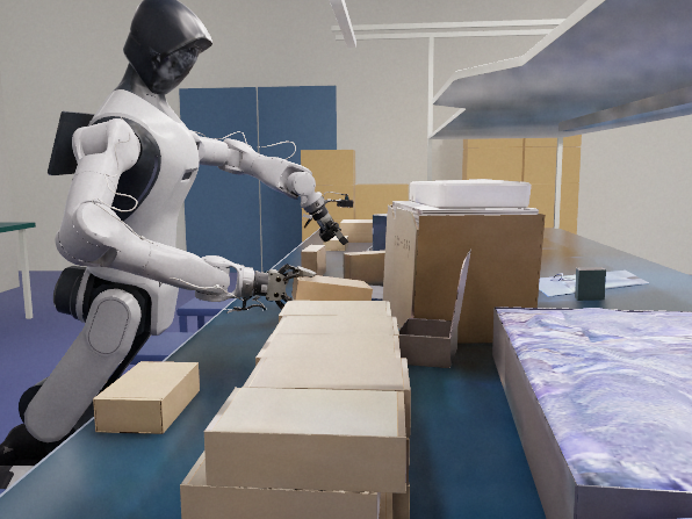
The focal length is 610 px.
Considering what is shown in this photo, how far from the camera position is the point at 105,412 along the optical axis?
0.950m

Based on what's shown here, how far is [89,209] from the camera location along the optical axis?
4.026ft

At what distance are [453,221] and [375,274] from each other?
0.770m

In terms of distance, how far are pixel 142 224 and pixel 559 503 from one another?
1.290 metres

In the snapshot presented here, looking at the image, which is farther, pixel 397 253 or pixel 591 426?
pixel 397 253

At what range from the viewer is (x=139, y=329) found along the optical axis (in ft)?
5.558

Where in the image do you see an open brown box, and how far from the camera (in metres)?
[425,339], 1.258 metres

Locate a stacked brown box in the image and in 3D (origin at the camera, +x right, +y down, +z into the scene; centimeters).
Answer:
(293, 368), at (-6.5, 13.4, 74.5)

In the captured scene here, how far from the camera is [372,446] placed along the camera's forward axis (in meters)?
0.559

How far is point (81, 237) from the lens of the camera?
1.207 meters

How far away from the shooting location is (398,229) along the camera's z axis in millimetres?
1568

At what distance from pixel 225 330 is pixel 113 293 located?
350 mm

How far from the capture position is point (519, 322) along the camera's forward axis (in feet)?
3.884

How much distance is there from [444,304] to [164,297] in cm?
78.7

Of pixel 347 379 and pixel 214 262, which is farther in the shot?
pixel 214 262

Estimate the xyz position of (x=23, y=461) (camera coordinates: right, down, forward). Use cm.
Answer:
(-106.2, 66.6, 199.1)

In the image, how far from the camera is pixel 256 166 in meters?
2.081

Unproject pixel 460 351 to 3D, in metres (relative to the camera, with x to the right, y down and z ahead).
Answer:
(0.258, 0.207, 1.374)

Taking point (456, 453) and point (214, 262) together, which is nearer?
point (456, 453)
